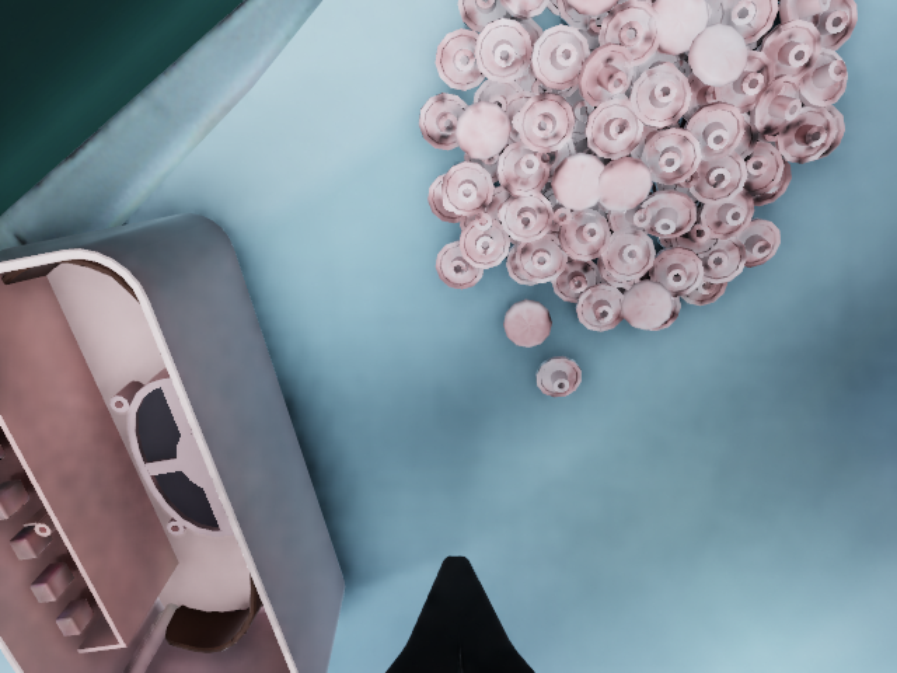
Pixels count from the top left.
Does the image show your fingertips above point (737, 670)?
Yes.
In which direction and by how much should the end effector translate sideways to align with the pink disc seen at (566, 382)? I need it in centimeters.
That's 3.9 centimeters right.
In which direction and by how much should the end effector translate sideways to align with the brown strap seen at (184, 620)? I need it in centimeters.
That's 11.1 centimeters left.
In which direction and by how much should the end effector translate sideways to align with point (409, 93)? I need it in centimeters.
That's 1.3 centimeters left.
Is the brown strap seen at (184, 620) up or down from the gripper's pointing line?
Go down.
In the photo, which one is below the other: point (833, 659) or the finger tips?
Point (833, 659) appears below the finger tips in the photo.
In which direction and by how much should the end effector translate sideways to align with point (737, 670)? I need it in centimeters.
That's 12.8 centimeters right.
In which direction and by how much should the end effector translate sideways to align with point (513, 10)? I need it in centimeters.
That's 1.6 centimeters right.
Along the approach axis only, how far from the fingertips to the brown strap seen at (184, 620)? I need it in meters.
0.086 meters in the pointing direction.
